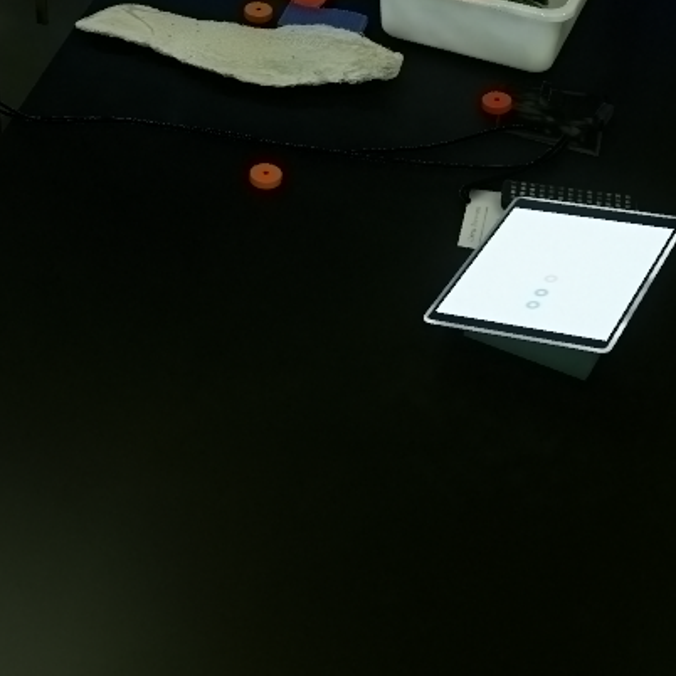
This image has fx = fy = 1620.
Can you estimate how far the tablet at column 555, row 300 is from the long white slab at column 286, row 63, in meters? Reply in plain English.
I'd say 0.54 metres.
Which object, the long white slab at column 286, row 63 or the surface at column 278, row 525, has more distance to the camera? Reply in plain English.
It's the long white slab at column 286, row 63.
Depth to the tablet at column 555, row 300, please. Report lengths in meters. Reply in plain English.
Maybe 1.60 metres.
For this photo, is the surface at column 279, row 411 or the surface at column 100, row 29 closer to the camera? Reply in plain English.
Looks like the surface at column 279, row 411.
